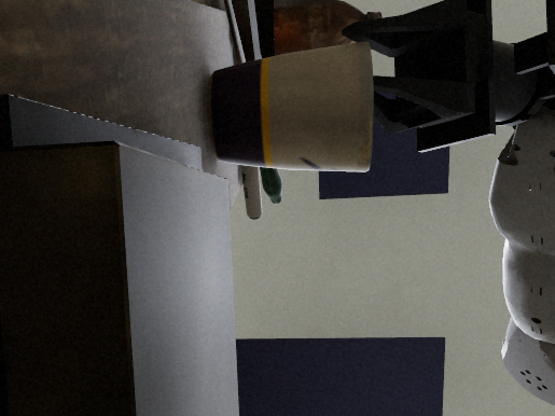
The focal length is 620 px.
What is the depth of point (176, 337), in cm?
10.9
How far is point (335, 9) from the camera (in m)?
0.733
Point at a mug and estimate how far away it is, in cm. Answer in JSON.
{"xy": [291, 92], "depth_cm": 38.6}
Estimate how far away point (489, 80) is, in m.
0.419
